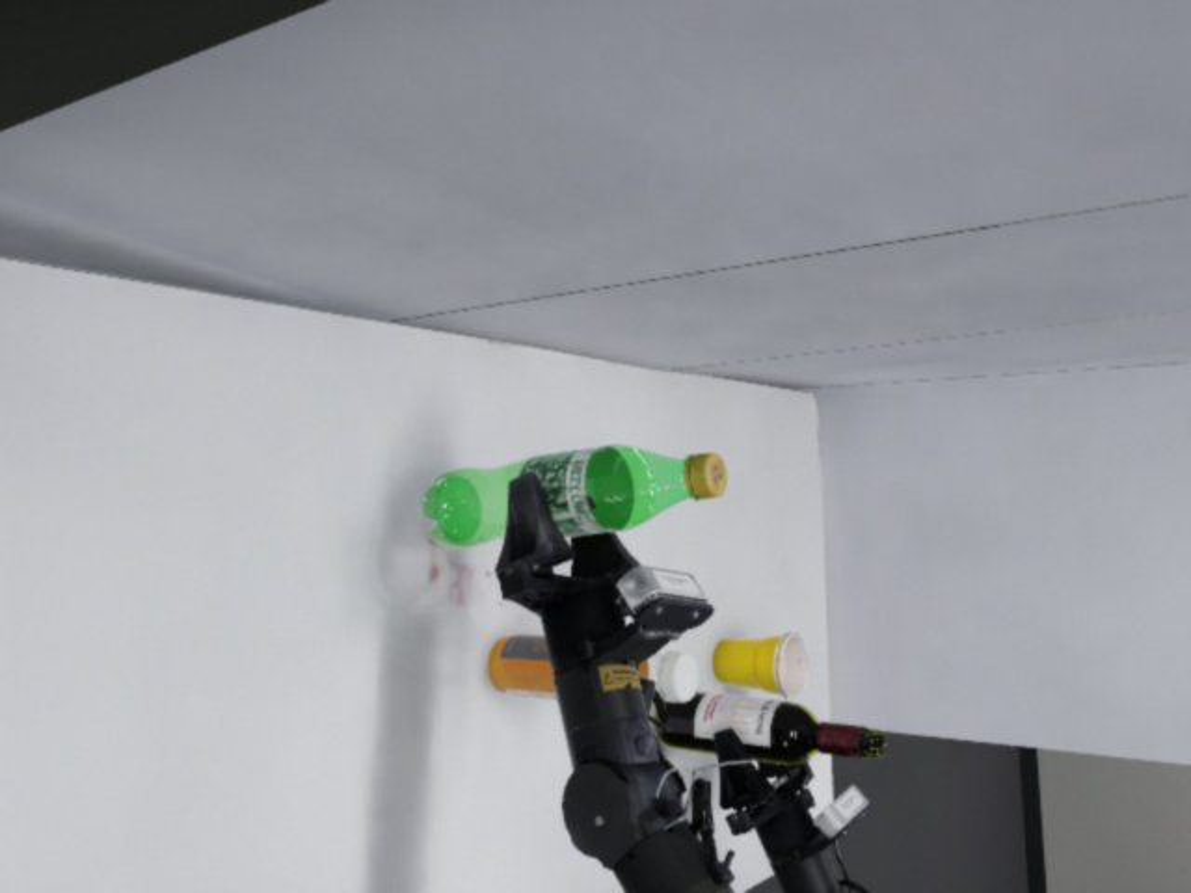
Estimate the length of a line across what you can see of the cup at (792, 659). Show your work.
Real size ≈ 7.3 cm
Opposite edges: (792, 632), (792, 699)
Size in the image = 699 - 632 = 67 px
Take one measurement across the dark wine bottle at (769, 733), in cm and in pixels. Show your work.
Real size ≈ 6.1 cm
Opposite edges: (765, 762), (774, 699)
Size in the image = √((774 - 765)² + (762 - 699)²) = 64 px
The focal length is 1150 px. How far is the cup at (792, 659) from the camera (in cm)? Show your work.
Depth = focal length · real size / size in the image = 1150 · 7.3 / 67 = 125.3 cm
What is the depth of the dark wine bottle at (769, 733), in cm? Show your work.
Depth = focal length · real size / size in the image = 1150 · 6.1 / 64 = 109.6 cm
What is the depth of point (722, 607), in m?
1.332
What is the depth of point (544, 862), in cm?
104.5
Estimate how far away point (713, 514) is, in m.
1.326
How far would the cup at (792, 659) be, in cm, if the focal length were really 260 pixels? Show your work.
Depth = focal length · real size / size in the image = 260 · 7.3 / 67 = 28.3 cm
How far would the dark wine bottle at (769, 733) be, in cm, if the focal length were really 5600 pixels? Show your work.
Depth = focal length · real size / size in the image = 5600 · 6.1 / 64 = 533.8 cm
